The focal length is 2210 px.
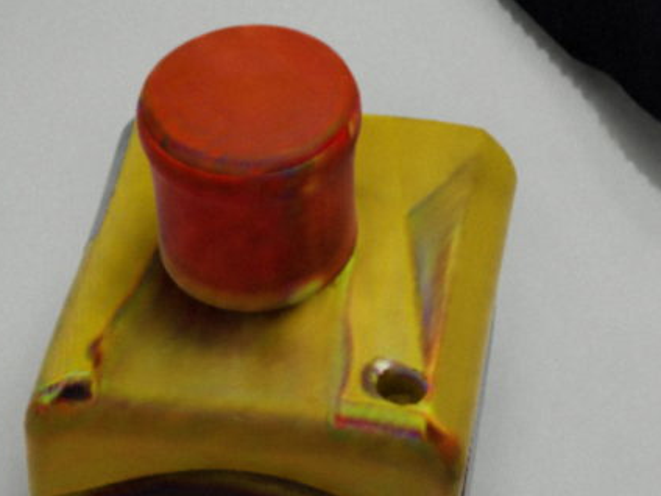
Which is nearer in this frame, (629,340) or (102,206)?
(102,206)

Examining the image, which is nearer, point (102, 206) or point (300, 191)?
point (300, 191)

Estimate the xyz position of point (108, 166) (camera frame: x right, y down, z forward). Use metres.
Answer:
(-0.049, -0.018, 0.489)

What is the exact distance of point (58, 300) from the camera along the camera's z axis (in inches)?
18.30

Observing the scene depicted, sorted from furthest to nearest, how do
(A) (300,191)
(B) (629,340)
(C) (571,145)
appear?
1. (C) (571,145)
2. (B) (629,340)
3. (A) (300,191)

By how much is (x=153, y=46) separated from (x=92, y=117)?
25 mm

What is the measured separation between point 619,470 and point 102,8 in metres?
0.173

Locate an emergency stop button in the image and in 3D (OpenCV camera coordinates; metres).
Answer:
[250, 398], at (-0.014, 0.025, 0.373)

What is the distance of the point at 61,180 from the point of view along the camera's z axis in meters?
0.486

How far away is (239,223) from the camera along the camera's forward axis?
366 mm

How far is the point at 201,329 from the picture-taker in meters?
0.382

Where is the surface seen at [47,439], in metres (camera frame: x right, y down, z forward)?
(-0.049, 0.033, 0.381)

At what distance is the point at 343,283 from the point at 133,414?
1.72 inches

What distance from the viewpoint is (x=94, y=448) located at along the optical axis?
1.249ft

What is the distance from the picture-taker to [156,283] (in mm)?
390

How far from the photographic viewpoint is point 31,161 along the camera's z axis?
49.0 centimetres

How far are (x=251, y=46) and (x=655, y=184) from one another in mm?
137

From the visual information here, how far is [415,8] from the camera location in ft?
1.694
